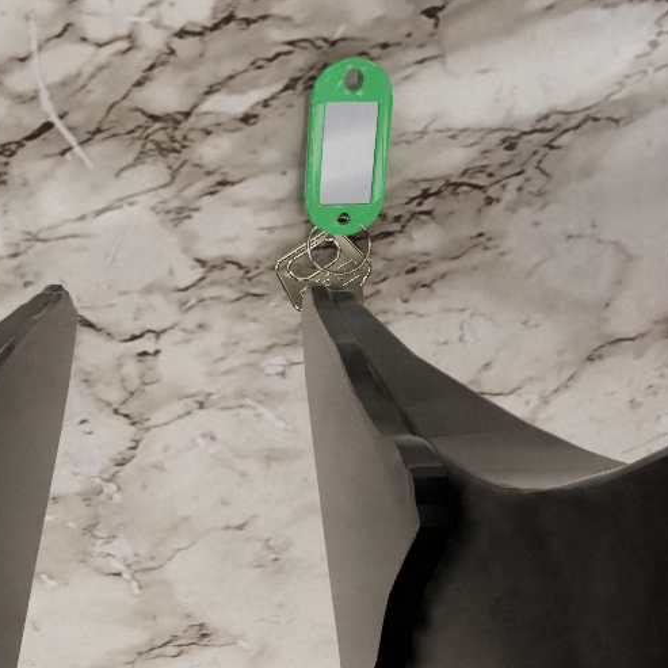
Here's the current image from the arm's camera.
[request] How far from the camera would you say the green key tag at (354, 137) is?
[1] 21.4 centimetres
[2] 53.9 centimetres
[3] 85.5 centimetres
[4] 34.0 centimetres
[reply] [1] 21.4 centimetres
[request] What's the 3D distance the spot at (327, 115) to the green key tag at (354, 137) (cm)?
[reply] 1.0 centimetres.
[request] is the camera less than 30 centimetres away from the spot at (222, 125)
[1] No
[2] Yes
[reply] [2] Yes
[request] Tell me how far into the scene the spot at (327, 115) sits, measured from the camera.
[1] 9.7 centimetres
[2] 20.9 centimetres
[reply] [2] 20.9 centimetres
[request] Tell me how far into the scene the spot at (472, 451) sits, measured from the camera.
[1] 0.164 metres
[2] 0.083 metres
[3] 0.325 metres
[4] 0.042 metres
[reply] [2] 0.083 metres
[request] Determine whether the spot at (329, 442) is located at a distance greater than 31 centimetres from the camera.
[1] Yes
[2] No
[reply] [2] No
